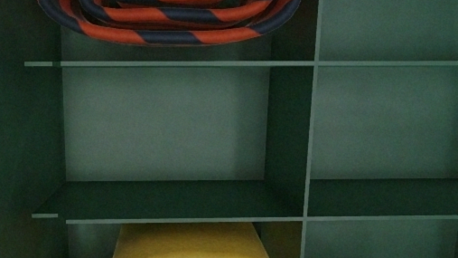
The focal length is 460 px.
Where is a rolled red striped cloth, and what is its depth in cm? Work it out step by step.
Location: (183, 12)
Endpoints: (40, 5), (298, 5)
Span in the image = 298 − 40 = 258 px
True span ≈ 9.0 cm
Distance = focal length × true span ÷ span in the image = 460 × 9.0 ÷ 258 = 16.0 cm
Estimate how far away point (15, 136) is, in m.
0.178
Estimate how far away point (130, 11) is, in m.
0.169
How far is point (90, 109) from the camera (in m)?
0.236
